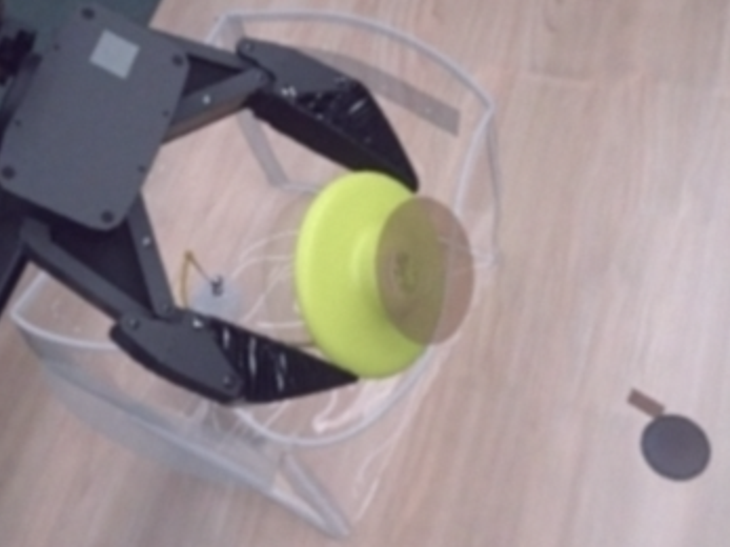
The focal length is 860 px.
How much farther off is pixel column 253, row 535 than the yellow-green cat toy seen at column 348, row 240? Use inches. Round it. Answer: around 10 inches
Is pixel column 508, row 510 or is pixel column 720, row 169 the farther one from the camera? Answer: pixel column 720, row 169
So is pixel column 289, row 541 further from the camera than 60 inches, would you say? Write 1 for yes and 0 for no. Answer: 0
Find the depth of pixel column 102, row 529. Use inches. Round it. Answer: around 24 inches
